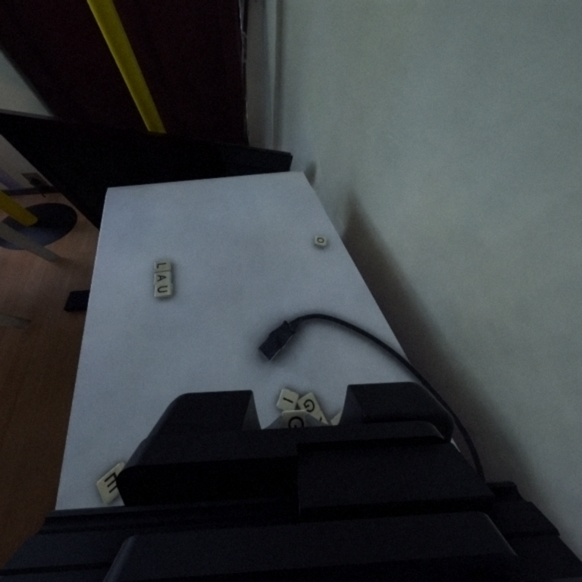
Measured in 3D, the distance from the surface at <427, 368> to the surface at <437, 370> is 19 mm.
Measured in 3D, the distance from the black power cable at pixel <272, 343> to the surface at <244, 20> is 1233 mm.
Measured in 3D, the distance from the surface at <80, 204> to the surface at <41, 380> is 652 mm.
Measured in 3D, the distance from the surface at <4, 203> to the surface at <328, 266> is 1492 mm.
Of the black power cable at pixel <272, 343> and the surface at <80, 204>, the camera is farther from the surface at <80, 204>.
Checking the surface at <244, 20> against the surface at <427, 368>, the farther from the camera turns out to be the surface at <244, 20>.
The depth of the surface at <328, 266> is 290 mm.
